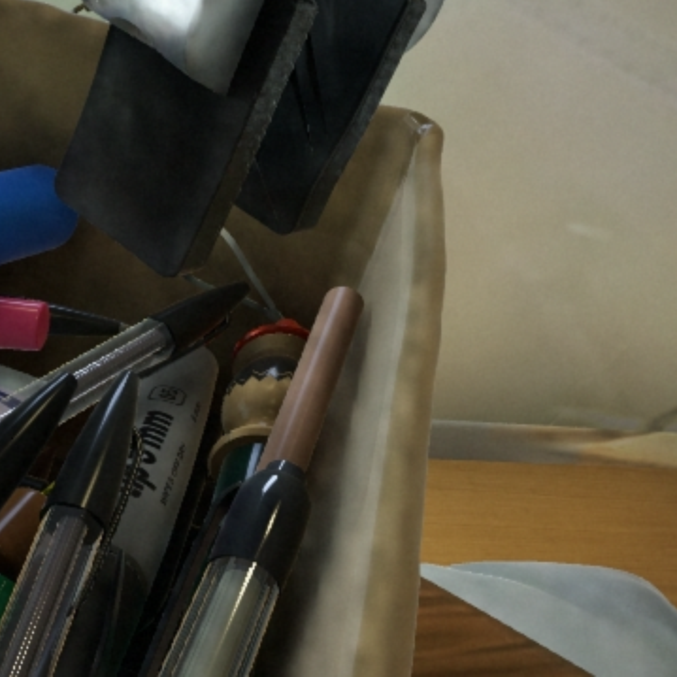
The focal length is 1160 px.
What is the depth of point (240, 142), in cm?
13.0
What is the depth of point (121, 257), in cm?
25.2
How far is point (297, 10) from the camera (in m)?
0.122
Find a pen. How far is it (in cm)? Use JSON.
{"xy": [236, 625], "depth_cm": 14.4}
